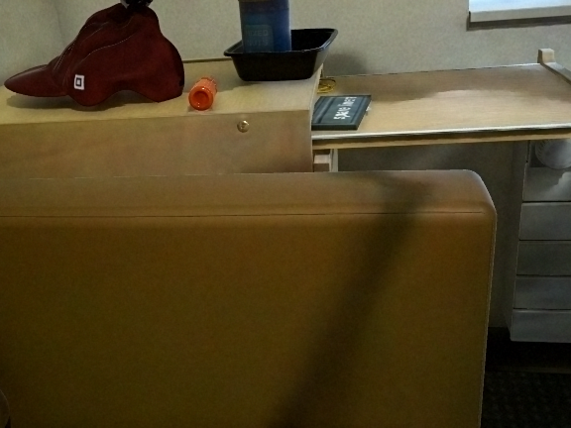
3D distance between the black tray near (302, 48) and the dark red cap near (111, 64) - 367 mm
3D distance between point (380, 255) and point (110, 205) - 260 mm
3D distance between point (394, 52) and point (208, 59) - 344 mm
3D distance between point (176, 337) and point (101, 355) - 93 mm
